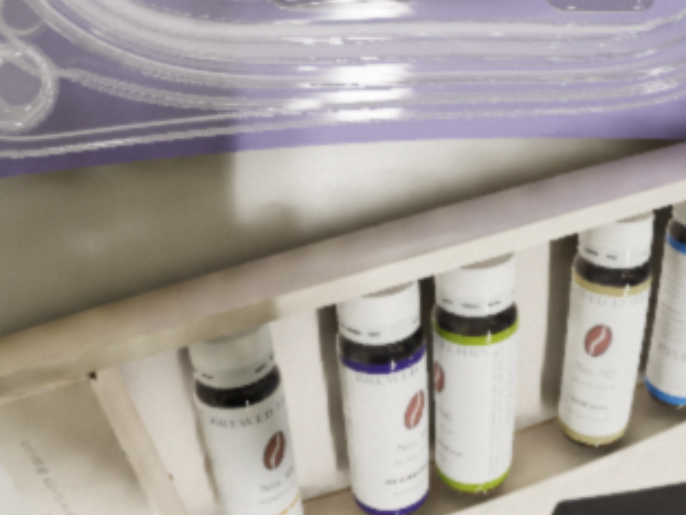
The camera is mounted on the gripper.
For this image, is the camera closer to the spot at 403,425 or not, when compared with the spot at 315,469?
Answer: yes
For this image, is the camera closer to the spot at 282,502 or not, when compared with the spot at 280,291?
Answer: no
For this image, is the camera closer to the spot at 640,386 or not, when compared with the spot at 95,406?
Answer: no
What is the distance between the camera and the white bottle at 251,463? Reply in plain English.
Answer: About 17.1 centimetres.
